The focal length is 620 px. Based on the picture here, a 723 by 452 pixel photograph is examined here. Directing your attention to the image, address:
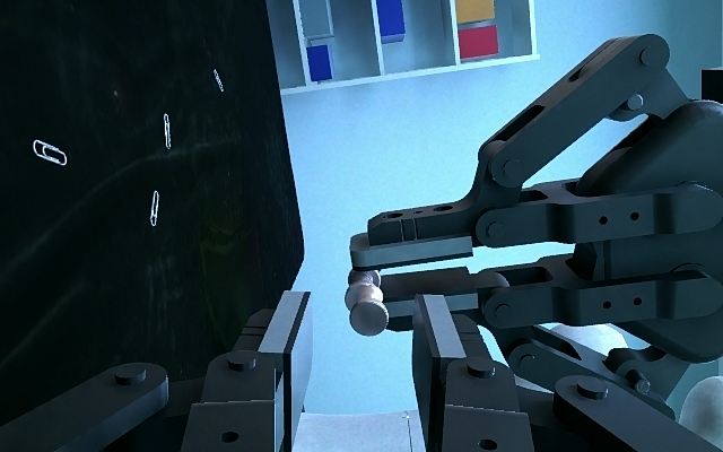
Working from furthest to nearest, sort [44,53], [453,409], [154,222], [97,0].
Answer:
1. [154,222]
2. [97,0]
3. [44,53]
4. [453,409]

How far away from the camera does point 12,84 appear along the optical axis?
0.888 feet

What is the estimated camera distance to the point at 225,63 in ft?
2.18

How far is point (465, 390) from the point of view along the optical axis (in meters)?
0.11

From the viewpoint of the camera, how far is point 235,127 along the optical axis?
2.209ft

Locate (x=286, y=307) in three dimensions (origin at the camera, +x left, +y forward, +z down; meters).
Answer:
(0.017, 0.141, 0.019)

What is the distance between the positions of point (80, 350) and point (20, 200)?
79 millimetres

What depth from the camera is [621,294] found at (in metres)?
0.18

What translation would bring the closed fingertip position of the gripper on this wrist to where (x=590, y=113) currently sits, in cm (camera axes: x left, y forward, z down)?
(-6.5, 2.4, -6.0)

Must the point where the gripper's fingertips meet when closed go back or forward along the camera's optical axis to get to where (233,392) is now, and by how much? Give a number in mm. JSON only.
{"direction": "back", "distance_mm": 49}

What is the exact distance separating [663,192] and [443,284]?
0.07m

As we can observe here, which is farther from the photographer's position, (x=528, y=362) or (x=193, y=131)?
(x=193, y=131)

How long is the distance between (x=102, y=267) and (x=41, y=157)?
0.07 m

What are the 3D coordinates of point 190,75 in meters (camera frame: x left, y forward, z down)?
(0.148, 0.533, -0.130)

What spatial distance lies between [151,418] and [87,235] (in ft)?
0.79

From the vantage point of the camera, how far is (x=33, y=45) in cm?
29.1

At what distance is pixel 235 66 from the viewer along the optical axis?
2.334ft

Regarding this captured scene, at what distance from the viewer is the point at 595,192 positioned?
186mm

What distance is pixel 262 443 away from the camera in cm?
8.1

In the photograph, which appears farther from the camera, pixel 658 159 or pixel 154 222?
pixel 154 222

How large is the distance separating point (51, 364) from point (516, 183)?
0.712 ft

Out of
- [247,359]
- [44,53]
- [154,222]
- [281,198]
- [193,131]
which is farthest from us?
[281,198]

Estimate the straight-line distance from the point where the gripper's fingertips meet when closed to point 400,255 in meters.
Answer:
0.04

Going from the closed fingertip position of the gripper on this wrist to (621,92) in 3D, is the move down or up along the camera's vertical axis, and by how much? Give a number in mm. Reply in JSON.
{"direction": "up", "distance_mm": 66}

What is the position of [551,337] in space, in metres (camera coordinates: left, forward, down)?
(-0.066, 0.214, 0.039)

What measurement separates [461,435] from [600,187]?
4.84 inches

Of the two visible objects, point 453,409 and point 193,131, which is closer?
point 453,409
